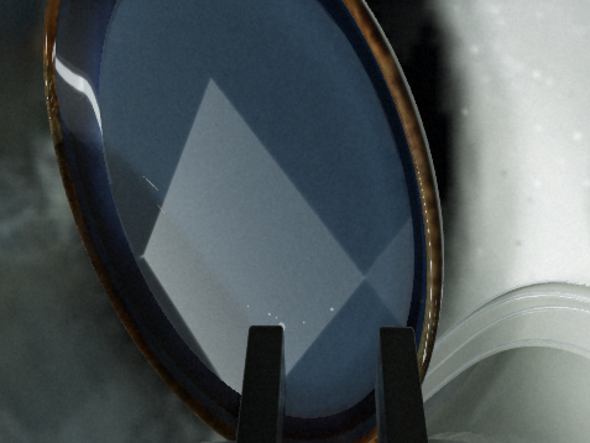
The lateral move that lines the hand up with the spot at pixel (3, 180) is 7 in left.
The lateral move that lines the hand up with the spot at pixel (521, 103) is 2 in right.
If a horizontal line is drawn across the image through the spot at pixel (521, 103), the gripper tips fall below it.
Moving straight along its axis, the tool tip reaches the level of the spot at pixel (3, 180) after 8 in.
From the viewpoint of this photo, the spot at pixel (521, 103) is 7 in away.
